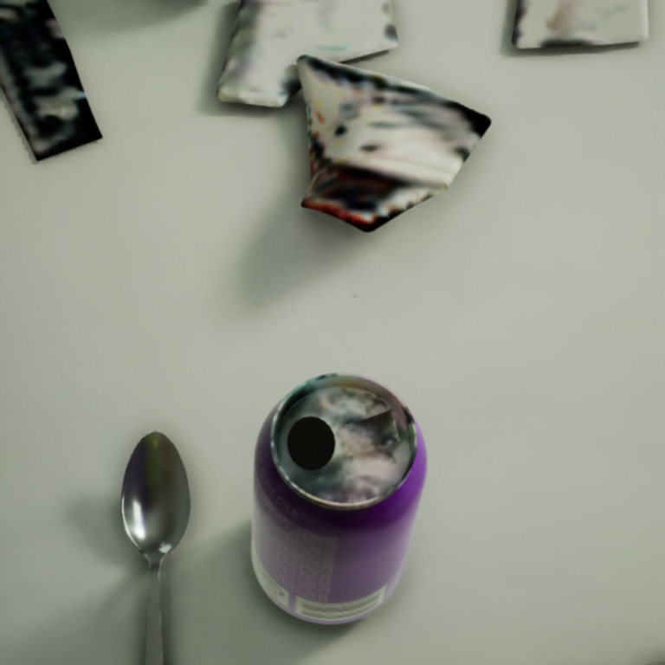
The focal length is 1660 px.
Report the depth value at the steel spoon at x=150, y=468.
About 0.725 m
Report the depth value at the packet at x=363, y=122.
About 0.807 m
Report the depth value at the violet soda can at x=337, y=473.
About 0.613 m
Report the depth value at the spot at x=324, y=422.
About 0.622 m
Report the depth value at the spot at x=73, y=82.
About 0.835 m
